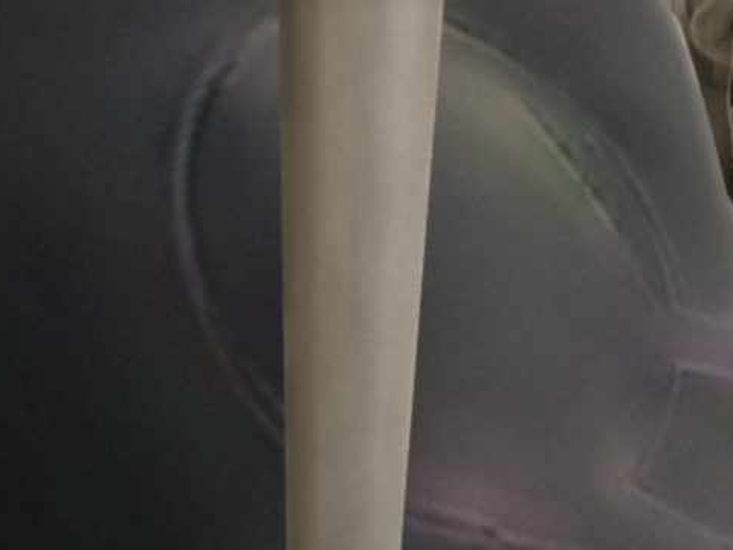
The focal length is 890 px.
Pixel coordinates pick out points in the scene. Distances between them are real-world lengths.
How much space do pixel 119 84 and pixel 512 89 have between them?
0.353 feet

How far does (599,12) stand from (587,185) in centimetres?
4.5

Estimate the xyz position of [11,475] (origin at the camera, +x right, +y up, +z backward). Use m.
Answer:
(-0.064, -0.036, -0.157)

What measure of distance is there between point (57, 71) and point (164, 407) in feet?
0.207

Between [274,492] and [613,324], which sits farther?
[613,324]

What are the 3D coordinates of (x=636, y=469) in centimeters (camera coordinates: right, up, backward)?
(7.2, -5.2, -24.2)

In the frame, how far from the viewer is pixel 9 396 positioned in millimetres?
152

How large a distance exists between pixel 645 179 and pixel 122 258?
153 millimetres

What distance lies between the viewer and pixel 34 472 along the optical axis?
0.158m

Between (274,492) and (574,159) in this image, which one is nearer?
(274,492)

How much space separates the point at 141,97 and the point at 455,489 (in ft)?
0.380

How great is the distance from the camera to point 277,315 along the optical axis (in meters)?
0.178

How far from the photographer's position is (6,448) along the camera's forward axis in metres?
0.155

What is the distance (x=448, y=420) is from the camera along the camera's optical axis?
208mm

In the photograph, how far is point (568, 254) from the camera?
0.758ft

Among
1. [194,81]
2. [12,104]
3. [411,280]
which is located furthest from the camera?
[194,81]

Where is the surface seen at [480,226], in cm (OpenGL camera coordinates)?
(2.8, 1.2, -21.8)

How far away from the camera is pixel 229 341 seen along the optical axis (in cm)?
17.1

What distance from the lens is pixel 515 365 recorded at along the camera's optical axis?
0.219 metres

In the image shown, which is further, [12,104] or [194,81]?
[194,81]

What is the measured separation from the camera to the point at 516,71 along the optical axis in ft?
0.733

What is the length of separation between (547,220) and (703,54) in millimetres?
1564

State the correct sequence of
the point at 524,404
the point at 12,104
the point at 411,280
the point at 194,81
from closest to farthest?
the point at 411,280 → the point at 12,104 → the point at 194,81 → the point at 524,404
